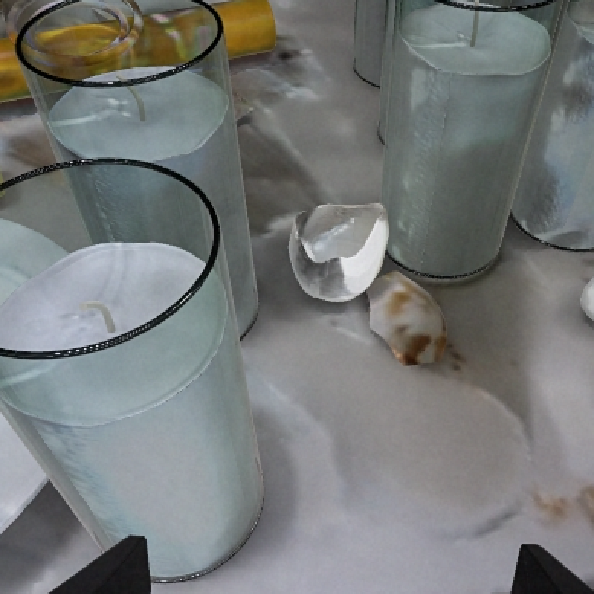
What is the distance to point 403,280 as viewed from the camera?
336 millimetres

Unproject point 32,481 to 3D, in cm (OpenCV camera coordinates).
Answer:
(-9.5, 6.7, 23.4)

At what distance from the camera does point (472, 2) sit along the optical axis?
303mm

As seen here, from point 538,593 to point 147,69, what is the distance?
247 mm

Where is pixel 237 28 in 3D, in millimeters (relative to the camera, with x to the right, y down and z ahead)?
(-42, -191, 470)

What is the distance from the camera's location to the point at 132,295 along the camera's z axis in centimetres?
19.4

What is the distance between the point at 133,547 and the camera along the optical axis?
102 millimetres

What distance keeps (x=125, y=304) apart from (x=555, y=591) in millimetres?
141

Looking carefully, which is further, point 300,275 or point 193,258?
point 300,275

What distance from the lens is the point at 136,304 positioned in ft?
0.62

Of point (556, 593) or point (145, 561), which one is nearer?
point (556, 593)

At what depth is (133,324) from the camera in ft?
0.61

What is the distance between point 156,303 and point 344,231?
17.3cm

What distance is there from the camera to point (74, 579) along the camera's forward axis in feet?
0.29

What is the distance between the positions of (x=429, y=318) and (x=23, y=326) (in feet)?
0.61

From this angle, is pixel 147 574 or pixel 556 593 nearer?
pixel 556 593

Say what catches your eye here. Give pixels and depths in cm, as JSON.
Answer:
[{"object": "plain candle jar", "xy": [98, 361], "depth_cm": 13.9}, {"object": "broken eggshell", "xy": [330, 237], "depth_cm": 34.7}]

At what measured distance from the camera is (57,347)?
18.0 cm
